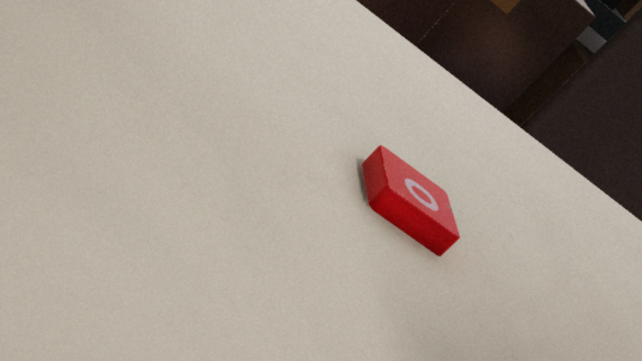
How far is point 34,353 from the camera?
0.189 meters

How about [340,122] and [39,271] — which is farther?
[340,122]

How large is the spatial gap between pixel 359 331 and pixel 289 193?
0.173 ft

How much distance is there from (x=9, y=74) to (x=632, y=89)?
1167 millimetres

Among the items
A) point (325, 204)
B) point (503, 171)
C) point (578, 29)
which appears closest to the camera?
point (325, 204)

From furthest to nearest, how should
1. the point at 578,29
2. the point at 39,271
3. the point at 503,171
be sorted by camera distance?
the point at 578,29 > the point at 503,171 > the point at 39,271

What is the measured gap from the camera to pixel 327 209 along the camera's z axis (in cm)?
32.9

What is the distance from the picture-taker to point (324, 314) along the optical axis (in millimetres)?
277

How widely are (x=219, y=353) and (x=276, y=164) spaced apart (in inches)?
4.19

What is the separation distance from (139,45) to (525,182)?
0.801 ft

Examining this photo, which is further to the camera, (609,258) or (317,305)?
(609,258)

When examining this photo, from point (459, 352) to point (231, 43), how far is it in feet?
0.444

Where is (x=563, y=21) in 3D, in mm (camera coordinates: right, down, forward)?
(418, -273, 1965)

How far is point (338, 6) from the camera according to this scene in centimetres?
52.3

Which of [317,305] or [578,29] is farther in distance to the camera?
[578,29]

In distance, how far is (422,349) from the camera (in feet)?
0.990

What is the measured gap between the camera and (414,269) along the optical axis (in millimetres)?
341

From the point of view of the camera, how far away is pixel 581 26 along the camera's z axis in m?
1.970

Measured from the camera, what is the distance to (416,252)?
35.3 centimetres

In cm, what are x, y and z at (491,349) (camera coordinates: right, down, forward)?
(5.1, 5.1, 33.6)

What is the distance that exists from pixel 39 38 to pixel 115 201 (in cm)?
6.0

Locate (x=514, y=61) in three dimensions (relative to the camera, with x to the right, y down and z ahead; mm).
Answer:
(340, -210, 1996)

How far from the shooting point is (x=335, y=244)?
31.4 cm
